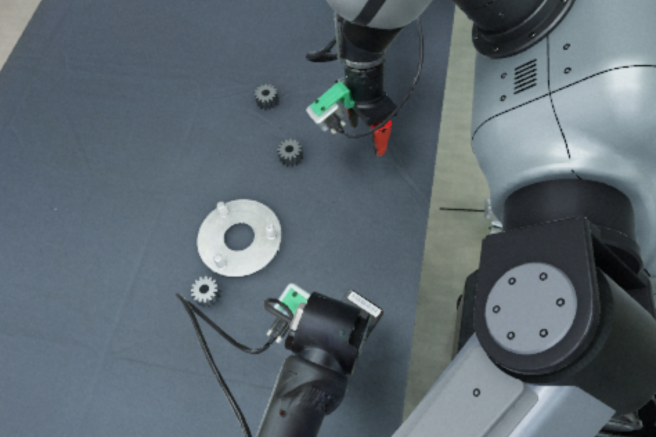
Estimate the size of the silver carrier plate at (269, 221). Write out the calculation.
True size: about 13.8 cm
Opposite edges: (197, 238), (282, 238)
Apparent size = 282 - 197 = 85 px
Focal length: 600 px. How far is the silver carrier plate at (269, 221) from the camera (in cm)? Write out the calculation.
Depth = focal length * true size / apparent size = 600 * 13.8 / 85 = 97.4 cm
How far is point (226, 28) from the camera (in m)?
1.224
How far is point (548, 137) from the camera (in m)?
0.420
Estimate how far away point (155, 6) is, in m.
1.283
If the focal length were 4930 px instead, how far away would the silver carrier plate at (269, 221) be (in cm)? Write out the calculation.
Depth = focal length * true size / apparent size = 4930 * 13.8 / 85 = 800.4 cm
